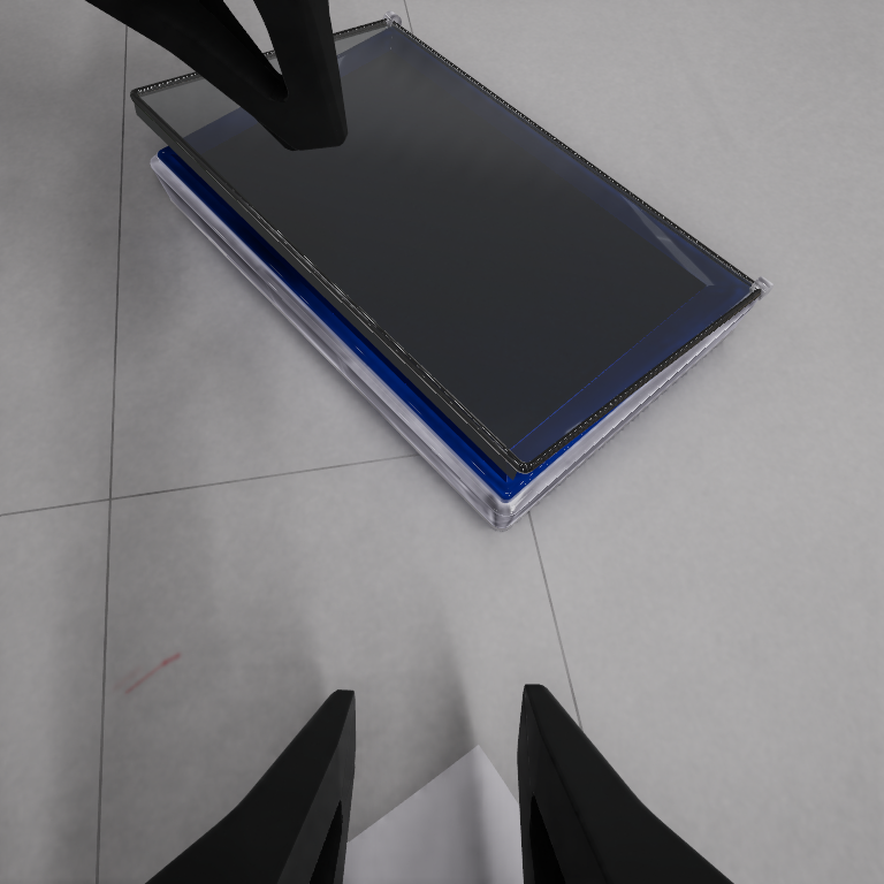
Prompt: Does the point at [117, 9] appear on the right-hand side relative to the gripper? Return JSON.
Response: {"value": false}

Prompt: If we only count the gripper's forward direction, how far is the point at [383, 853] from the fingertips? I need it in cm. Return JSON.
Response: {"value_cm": 0.6}

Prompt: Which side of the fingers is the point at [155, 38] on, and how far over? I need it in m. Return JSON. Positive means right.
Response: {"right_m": -0.058}

